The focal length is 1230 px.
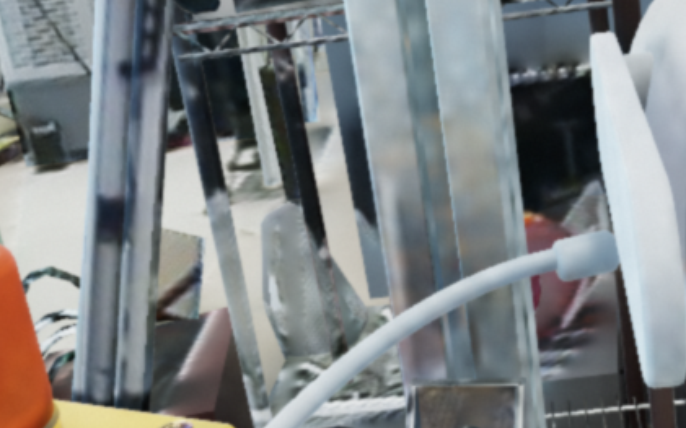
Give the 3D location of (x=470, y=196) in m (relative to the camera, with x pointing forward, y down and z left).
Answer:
(0.279, -0.004, -0.029)

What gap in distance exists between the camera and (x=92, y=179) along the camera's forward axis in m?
1.07

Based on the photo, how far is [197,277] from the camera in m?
1.78

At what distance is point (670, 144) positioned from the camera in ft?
0.58

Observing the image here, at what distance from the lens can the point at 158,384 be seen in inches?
65.56

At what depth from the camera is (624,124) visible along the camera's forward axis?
0.483 feet

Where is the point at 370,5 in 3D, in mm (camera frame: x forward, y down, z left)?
(271, -45, -6)

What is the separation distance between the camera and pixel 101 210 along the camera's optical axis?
3.519 feet

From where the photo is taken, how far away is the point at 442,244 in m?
0.29

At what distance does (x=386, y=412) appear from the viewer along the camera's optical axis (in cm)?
155.8

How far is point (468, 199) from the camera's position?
279 mm
